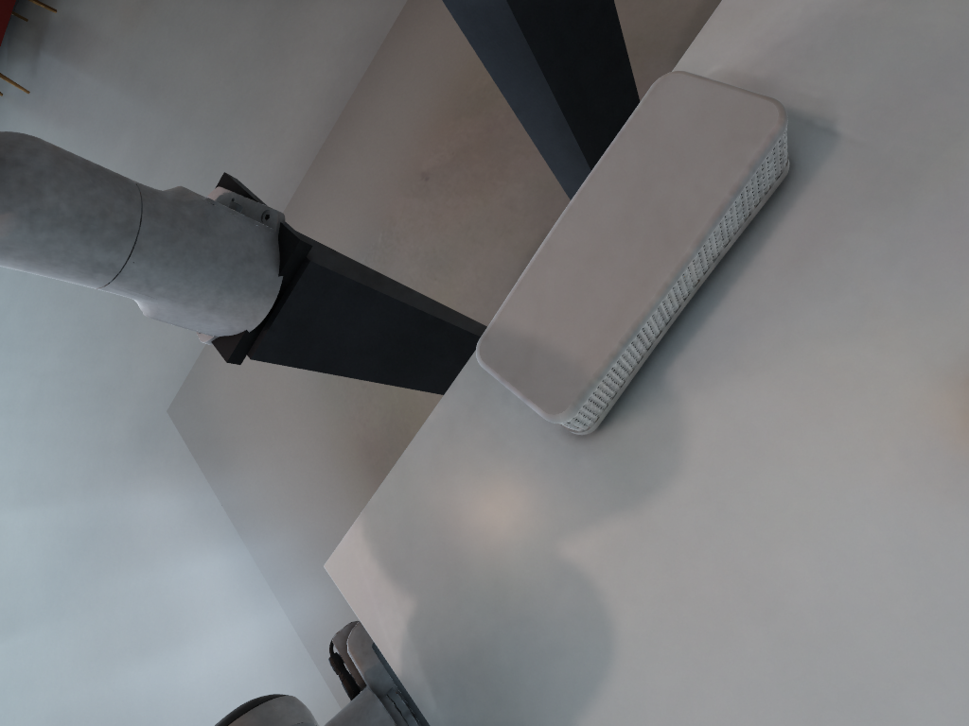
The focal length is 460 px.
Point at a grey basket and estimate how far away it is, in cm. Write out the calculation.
Location: (720, 174)
Edge pixels: (524, 402), (748, 89)
Apparent size = sqrt((748 - 524)^2 + (402 - 89)^2) = 385 px
True size: about 23.2 cm
Depth = focal length * true size / apparent size = 460 * 23.2 / 385 = 27.7 cm
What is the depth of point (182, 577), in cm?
172.0
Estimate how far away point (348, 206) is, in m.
1.62
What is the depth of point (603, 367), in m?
0.29
